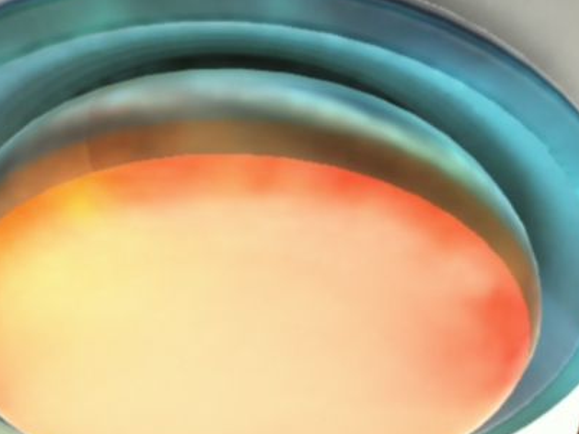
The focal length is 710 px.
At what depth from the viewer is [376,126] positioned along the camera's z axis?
6.9 centimetres

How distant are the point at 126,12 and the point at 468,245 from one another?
4.0 cm

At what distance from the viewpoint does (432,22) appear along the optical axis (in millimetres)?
63

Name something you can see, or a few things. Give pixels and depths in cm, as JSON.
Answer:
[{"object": "orange disc", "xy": [311, 241], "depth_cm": 6.9}]

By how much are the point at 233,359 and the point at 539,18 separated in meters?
0.053

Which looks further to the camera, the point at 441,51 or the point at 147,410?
the point at 147,410

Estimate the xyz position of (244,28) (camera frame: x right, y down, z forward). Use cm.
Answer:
(-0.4, -1.8, 6.7)

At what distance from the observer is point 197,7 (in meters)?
0.061

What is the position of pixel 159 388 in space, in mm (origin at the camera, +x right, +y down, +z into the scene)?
(-16, 21, 85)

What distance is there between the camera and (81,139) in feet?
0.217

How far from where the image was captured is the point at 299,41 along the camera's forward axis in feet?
0.238

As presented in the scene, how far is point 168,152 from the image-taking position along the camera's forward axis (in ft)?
0.212

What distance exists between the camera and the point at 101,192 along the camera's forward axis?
0.215ft

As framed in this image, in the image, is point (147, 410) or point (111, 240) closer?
point (111, 240)

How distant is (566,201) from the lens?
81mm

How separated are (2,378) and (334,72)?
5.3cm
